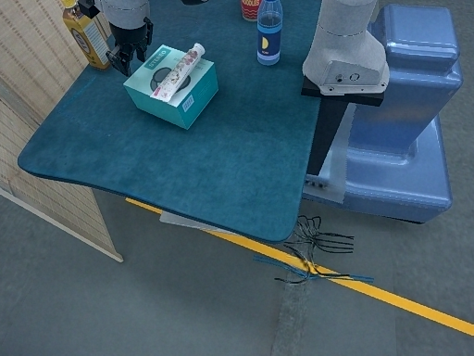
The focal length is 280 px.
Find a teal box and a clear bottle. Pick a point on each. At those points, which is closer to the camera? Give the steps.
Teal box: pixel (186, 96), depth ≈ 65.6 cm
Clear bottle: pixel (270, 54), depth ≈ 77.7 cm
Comparison: 65.6 < 77.7
Closer to the camera: teal box
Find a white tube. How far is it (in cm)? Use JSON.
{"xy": [167, 92], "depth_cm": 64.2}
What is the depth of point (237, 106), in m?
0.748
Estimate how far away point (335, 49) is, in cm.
64.6
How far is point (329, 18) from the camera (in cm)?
59.9
